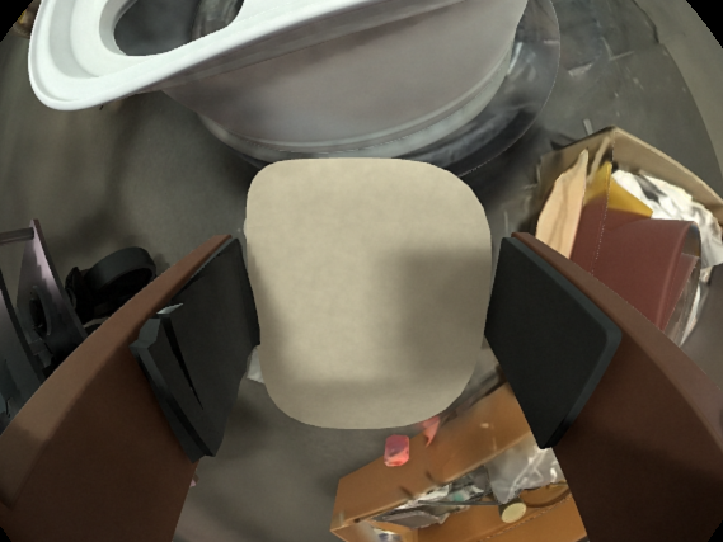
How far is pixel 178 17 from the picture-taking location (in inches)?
10.16

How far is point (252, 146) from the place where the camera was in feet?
1.078

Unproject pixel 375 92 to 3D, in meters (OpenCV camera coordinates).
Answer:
(0.010, -0.131, 0.192)

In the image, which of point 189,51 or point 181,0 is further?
point 181,0

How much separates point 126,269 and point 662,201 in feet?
2.820

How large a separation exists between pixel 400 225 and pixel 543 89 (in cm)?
37.0

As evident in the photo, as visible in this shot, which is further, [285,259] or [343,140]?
[343,140]

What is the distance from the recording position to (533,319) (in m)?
0.046

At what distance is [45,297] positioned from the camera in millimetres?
269

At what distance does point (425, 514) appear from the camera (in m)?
0.452

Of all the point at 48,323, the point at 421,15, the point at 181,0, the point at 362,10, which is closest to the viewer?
the point at 362,10

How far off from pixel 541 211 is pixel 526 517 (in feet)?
1.968

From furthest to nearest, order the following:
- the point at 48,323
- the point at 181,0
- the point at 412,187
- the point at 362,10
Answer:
the point at 48,323, the point at 181,0, the point at 362,10, the point at 412,187

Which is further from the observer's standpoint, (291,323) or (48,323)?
(48,323)

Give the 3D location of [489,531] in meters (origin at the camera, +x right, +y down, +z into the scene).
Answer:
(0.278, 0.552, 0.421)

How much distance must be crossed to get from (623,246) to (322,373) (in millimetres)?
331

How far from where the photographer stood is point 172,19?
249 millimetres

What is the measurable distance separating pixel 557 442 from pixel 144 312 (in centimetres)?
6.6

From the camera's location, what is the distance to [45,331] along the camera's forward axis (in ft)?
0.897

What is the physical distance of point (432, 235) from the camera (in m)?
0.063

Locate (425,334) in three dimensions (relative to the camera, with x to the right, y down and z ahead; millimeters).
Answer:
(15, 15, 67)

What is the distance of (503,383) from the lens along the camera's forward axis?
0.461 m

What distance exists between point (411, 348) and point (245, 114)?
23.0 cm
